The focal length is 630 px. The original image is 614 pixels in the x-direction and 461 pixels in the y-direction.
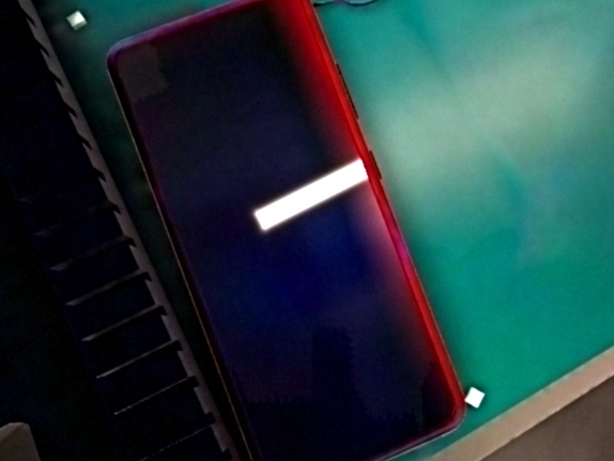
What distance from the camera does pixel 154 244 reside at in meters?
0.233

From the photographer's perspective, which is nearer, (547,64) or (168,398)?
(168,398)

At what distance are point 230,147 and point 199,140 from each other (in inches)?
0.44

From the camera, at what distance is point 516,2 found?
245mm

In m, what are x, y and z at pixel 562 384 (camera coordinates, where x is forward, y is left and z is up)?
(0.221, -0.091, -0.055)

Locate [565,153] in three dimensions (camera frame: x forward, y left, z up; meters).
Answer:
(0.233, -0.098, 0.029)

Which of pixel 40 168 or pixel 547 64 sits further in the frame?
pixel 547 64

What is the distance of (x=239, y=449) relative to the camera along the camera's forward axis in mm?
220

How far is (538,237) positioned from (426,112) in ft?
0.207

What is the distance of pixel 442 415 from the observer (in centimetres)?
20.7

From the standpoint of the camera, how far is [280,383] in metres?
0.211

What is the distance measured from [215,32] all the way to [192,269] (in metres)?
0.087

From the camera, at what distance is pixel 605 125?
0.769ft

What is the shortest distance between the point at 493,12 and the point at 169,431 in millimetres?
194

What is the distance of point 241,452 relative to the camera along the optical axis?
219 mm

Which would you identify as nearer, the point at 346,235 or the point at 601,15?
the point at 346,235

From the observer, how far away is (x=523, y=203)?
0.231m
